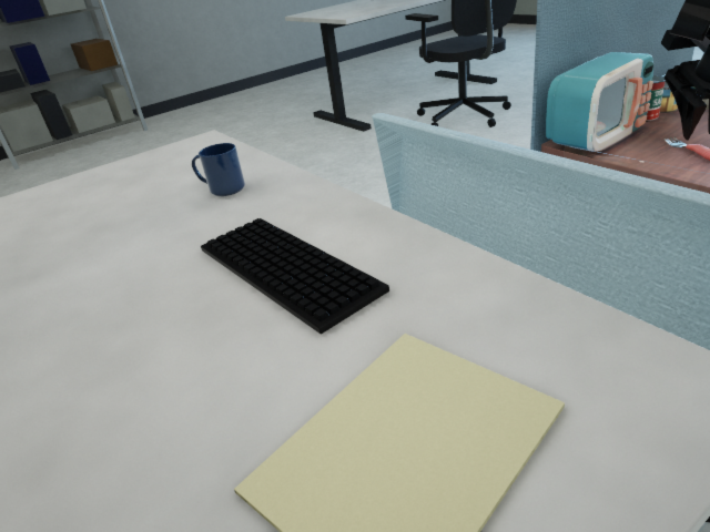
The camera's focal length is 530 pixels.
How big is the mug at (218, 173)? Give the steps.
Real size: about 12.1 cm
Opposite edges: (210, 145), (224, 195)
Apparent size = sqrt((224 - 210)^2 + (195 - 145)^2) = 52 px
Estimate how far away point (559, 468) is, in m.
0.501
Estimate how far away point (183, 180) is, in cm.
128.4
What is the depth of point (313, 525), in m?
0.476
